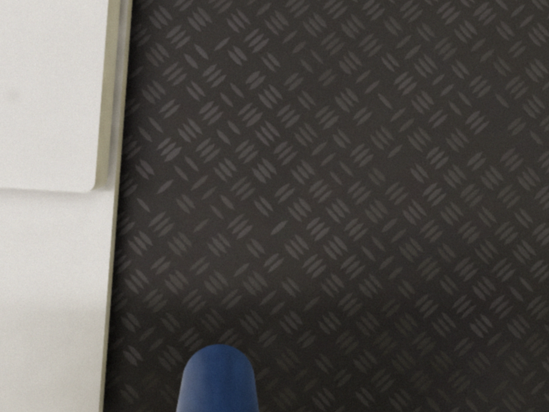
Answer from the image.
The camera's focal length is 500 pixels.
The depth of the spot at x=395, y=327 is 167 mm.
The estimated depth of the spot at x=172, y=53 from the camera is 150 mm.
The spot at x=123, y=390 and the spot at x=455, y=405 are 105 mm apart.
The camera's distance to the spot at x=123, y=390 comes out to 161 mm.
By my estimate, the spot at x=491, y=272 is 168 mm from the camera.
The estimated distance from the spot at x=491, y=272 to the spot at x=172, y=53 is 124 mm.
